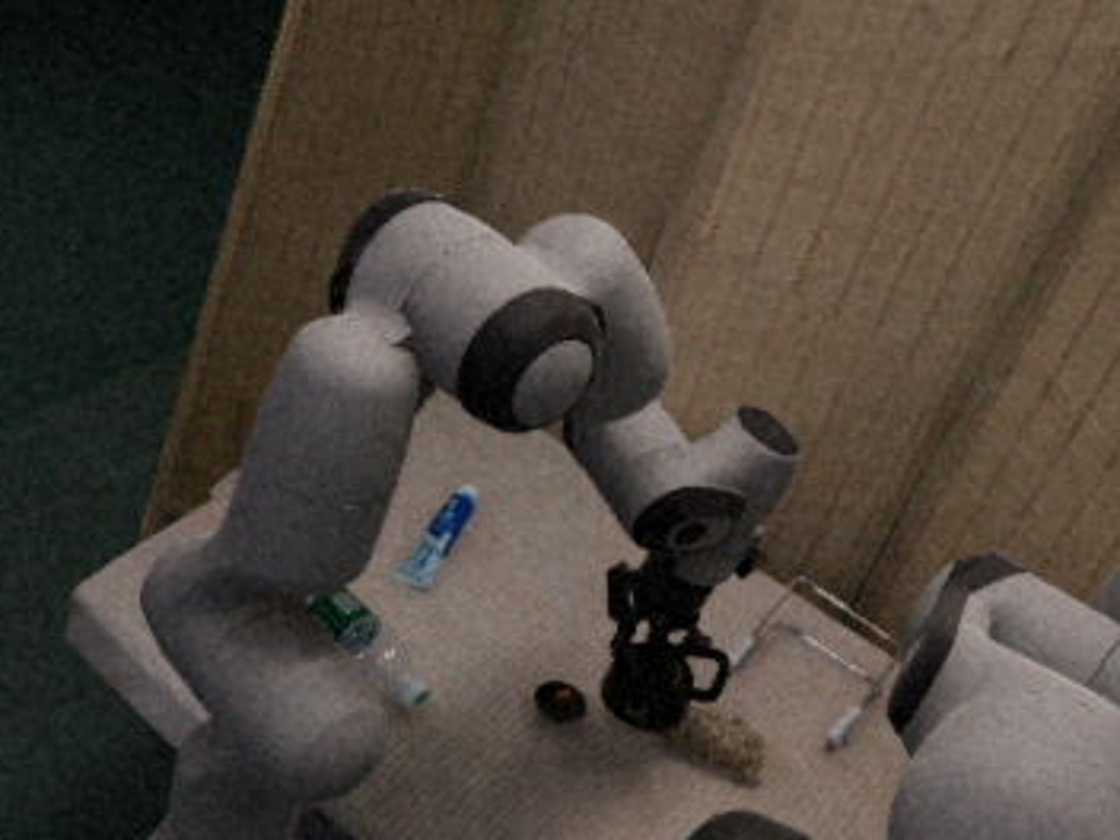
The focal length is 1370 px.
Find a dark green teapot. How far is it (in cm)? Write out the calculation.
Location: (660, 695)
Opposite edges: (601, 685), (721, 690)
Apparent span = √((721 − 601)² + (690 − 685)²) = 120 px
True span ≈ 12.8 cm
Depth = focal length × true span / apparent span = 1370 × 12.8 / 120 = 146.1 cm
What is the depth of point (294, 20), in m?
1.80
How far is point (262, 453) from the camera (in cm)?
93.3
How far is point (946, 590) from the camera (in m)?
0.85
